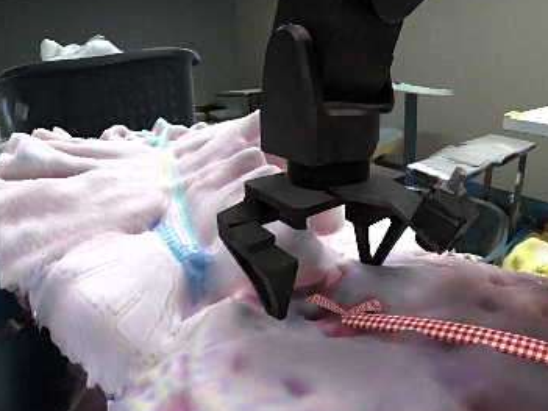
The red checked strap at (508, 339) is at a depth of 12.3 cm.
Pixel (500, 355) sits 12.0 cm from the camera.
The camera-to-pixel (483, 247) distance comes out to 82.3 cm.
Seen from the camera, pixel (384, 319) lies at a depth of 18.3 cm.
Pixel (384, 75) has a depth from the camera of 18.8 cm.
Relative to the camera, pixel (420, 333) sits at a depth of 15.8 cm.
